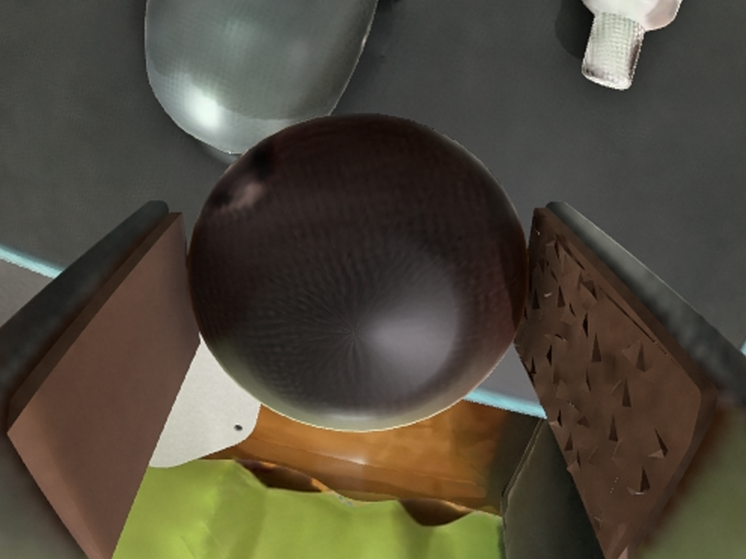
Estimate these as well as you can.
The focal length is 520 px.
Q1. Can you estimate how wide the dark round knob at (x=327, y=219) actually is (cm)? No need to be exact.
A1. I'd put it at 5 cm.

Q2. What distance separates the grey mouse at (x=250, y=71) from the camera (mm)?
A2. 123 mm from the camera.

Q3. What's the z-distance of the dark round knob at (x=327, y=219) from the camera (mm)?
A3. 65 mm from the camera.

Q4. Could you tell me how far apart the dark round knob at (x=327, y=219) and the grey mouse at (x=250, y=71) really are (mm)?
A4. About 74 mm.

